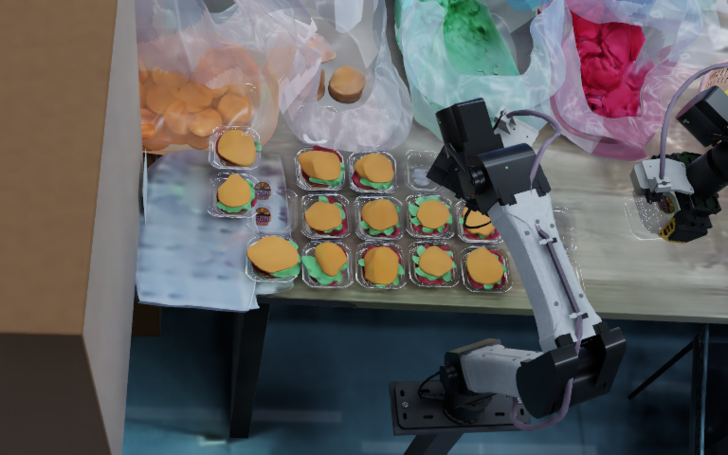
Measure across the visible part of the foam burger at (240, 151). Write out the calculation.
Actual size: about 7.0 cm
Edge pixels: (218, 138), (254, 160)
Apparent size = sqrt((254 - 218)^2 + (160 - 138)^2) = 42 px
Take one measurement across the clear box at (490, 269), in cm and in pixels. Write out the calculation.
Actual size: about 7.9 cm
Edge pixels: (461, 269), (509, 269)
Apparent size = 509 - 461 = 48 px
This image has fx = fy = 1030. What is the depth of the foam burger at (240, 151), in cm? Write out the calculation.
Distance = focal length * actual size / apparent size = 1030 * 7.0 / 42 = 171.7 cm
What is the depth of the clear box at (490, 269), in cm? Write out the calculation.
Distance = focal length * actual size / apparent size = 1030 * 7.9 / 48 = 169.5 cm
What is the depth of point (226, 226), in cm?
160.1
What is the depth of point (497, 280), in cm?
161.6
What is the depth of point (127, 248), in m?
1.345
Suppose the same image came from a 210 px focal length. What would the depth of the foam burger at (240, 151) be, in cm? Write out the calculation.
Distance = focal length * actual size / apparent size = 210 * 7.0 / 42 = 35.0 cm
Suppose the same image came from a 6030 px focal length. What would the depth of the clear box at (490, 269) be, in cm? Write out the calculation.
Distance = focal length * actual size / apparent size = 6030 * 7.9 / 48 = 992.4 cm
